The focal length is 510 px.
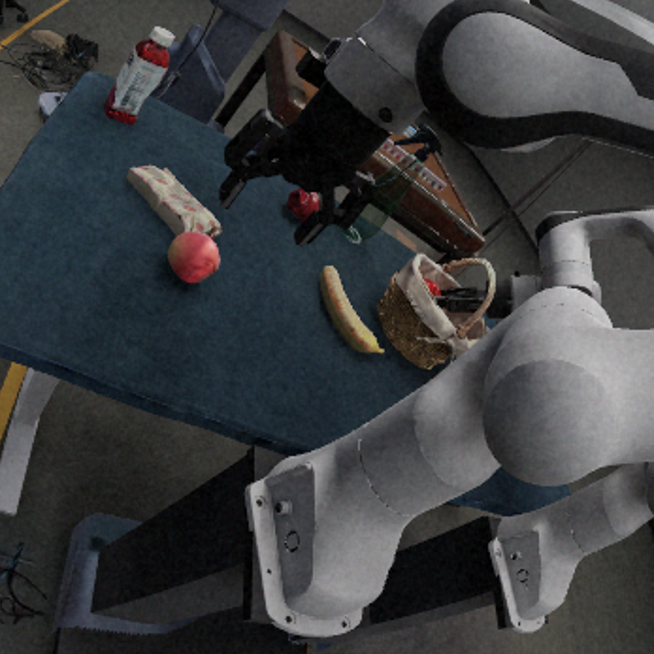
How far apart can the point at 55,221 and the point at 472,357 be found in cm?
52.1

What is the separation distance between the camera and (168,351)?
0.587 metres

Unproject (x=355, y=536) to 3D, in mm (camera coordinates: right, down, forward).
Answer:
(34, 203, 470)

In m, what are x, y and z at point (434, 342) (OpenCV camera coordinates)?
(0.192, 0.026, 0.895)

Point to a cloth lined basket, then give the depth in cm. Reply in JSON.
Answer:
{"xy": [415, 311], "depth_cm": 90.7}

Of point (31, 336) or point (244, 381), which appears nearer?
point (31, 336)

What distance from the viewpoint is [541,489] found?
43.01 inches

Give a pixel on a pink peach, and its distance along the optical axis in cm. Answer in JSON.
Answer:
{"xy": [193, 264], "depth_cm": 63.9}

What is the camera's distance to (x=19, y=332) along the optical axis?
45.8 cm

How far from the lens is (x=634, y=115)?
244 mm

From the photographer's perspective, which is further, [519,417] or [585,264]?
[585,264]

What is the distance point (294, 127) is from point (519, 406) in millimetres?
294

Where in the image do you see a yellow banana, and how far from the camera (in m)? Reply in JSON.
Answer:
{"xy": [338, 311], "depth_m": 0.847}

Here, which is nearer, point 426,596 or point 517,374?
point 517,374

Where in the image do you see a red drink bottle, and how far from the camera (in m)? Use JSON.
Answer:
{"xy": [125, 89], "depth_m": 0.759}

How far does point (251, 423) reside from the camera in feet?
2.010

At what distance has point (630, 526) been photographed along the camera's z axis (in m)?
0.692

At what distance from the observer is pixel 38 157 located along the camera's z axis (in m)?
0.621

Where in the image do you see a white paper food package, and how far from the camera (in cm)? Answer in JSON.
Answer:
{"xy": [183, 210], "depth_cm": 71.7}

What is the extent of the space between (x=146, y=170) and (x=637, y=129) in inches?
26.69

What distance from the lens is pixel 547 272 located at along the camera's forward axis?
0.835 metres

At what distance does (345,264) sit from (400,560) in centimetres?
61.1
